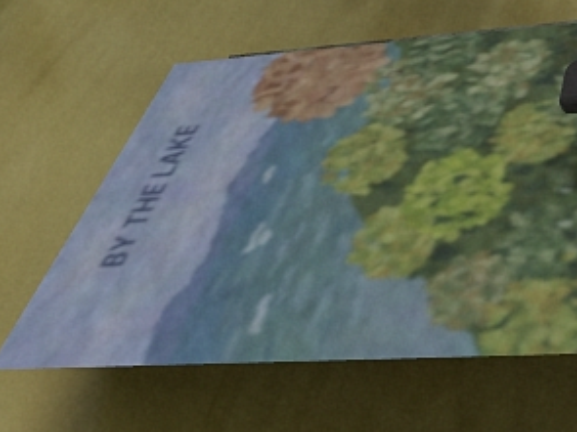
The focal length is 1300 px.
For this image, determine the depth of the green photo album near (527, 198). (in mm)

296

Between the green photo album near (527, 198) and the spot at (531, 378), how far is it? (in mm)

54

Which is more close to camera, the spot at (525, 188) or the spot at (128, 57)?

spot at (525, 188)

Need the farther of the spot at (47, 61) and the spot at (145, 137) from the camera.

spot at (47, 61)

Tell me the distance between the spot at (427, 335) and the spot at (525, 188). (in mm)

51

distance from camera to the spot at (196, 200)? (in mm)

335

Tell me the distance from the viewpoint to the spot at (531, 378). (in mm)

326

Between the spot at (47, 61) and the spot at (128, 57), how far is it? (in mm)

28

